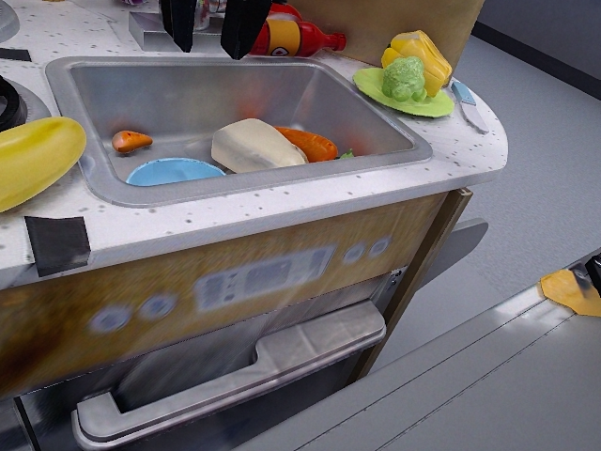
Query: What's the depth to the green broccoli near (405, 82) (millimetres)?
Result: approximately 372 mm
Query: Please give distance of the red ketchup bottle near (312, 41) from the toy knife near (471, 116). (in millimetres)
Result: approximately 172 mm
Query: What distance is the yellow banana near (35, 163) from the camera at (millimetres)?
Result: approximately 193 mm
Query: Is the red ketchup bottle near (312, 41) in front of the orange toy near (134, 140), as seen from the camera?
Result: no
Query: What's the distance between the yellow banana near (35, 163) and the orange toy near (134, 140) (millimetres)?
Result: approximately 174 mm
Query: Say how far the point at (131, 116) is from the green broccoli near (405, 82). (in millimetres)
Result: approximately 237 mm
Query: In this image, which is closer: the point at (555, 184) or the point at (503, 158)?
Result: the point at (503, 158)
